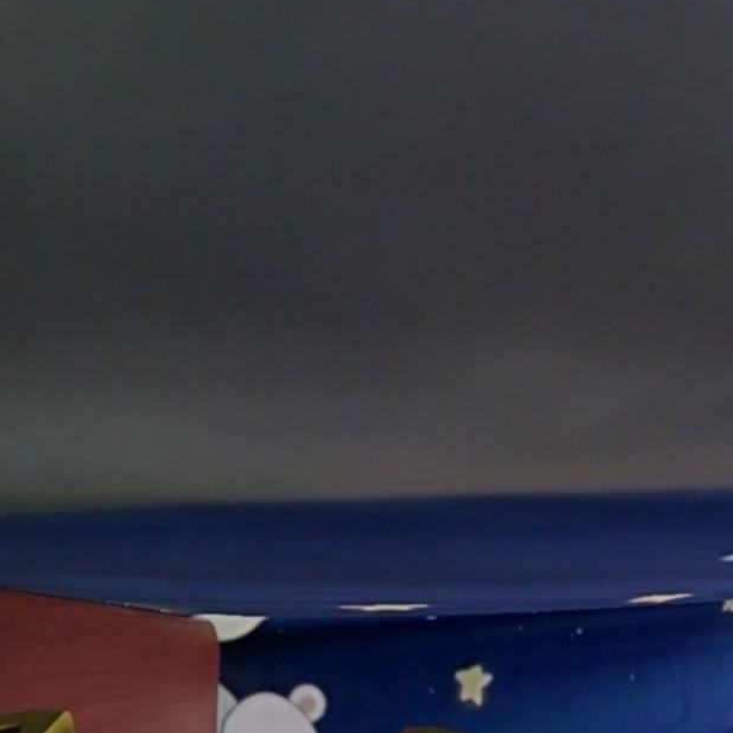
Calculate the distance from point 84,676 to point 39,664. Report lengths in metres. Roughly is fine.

0.06m

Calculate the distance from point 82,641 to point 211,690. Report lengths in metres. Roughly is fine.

0.30m

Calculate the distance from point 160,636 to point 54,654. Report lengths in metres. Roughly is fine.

0.18m

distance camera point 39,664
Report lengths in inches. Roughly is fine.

12in

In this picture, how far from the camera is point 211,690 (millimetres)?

605mm

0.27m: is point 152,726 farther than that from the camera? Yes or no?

Yes

